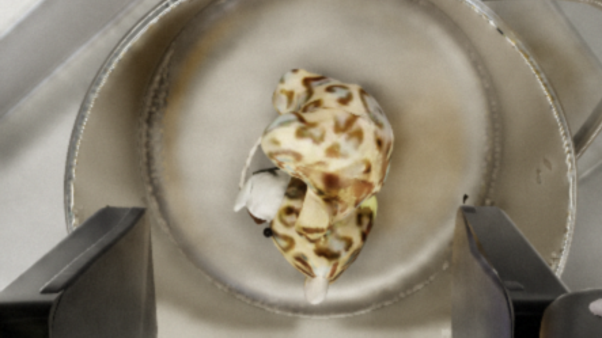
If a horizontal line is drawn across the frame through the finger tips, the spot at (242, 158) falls above it.
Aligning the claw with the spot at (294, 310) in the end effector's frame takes 12 mm to the left and 66 mm down.
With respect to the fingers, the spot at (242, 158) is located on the left.
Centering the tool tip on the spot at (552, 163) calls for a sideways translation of 60 mm to the right.
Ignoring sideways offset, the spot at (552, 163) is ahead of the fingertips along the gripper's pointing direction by 96 mm.
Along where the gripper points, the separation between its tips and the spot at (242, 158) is 144 mm.
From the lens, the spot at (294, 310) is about 264 mm away.
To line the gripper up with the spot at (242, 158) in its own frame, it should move 28 mm to the left and 13 mm down.
